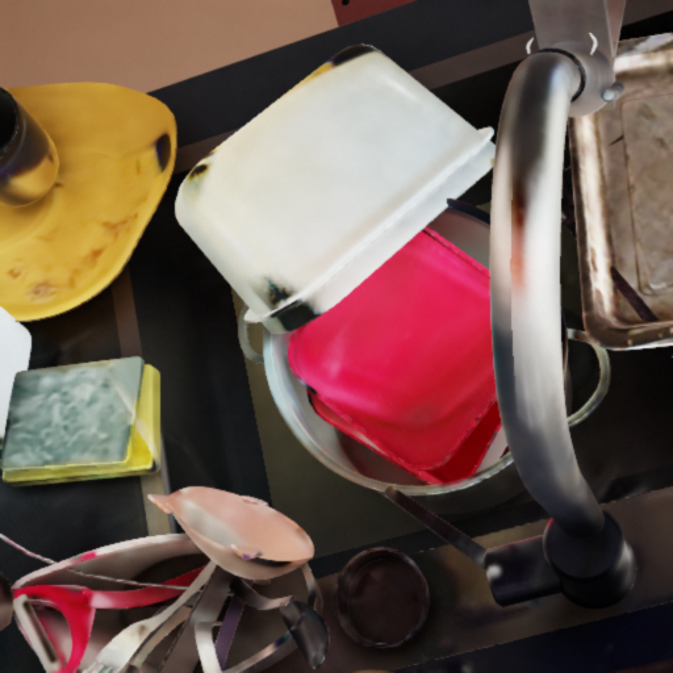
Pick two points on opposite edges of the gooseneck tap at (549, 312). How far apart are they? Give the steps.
Physical size ≈ 20.2 cm
Edge pixels: (541, 504), (562, 42)
Size in pixels = √((562 - 541)² + (504 - 42)²) = 462 px
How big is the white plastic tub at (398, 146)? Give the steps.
Physical size ≈ 20.5 cm
Edge pixels: (221, 273), (431, 93)
Size in pixels = √((431 - 221)² + (273 - 93)²) = 277 px
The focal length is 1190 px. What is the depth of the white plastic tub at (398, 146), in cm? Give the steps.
Depth = focal length · physical size / size in pixels = 1190 · 20.5 / 277 = 88.1 cm
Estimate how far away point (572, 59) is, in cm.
53.8
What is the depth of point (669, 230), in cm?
81.8
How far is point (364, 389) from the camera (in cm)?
86.5
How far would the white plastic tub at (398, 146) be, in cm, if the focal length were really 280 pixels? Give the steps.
Depth = focal length · physical size / size in pixels = 280 · 20.5 / 277 = 20.7 cm
